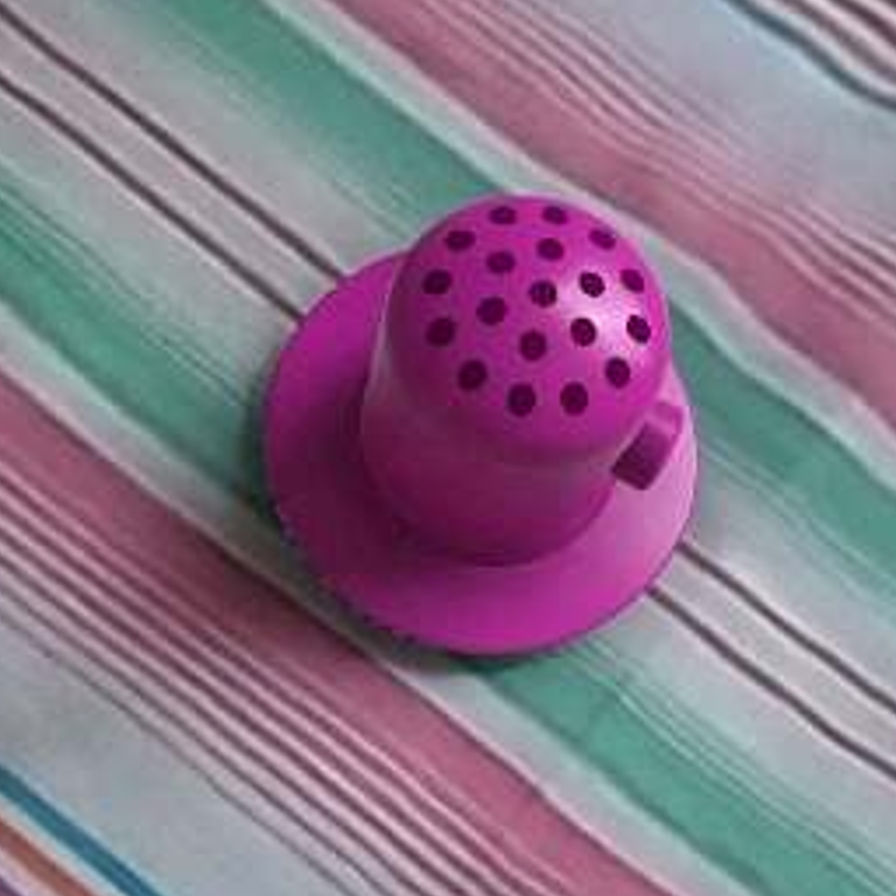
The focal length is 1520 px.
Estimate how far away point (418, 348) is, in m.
0.161
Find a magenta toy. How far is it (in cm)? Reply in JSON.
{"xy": [530, 502], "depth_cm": 17.4}
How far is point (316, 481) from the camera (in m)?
0.192
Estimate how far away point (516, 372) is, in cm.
15.9
